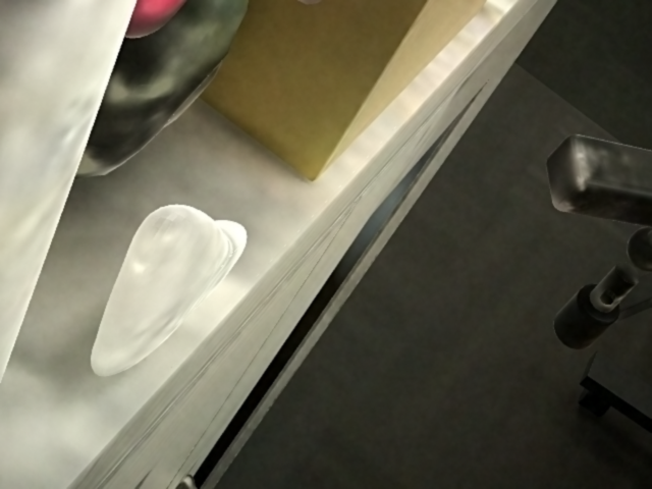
Operator: Please give distance of point <146, 346> from point <140, 273>. Report lengths in centimetres.
Robot: 5.6
Operator: Please give distance of point <138, 22> from point <215, 277>. Report lengths in centimetres.
Robot: 9.0
Operator: Please give distance of point <327, 145> from point <273, 82>. Report lengths in centimetres.
Robot: 3.1
Operator: is point <434, 40> more distant from the lens than point <146, 346>
Robot: yes
Operator: the depth at point <327, 145>? Report lengths in centimetres.
Robot: 54.0
Operator: camera to point <140, 273> distance pls
Report lengths in centimetres.
Robot: 37.6
Operator: From this vantage point, how far off is point <273, 82>? Report lengths in centimetres.
Robot: 53.7
Operator: What's the distance to point <138, 22> from the camera position? Report lengths in centimetres.
Robot: 39.1
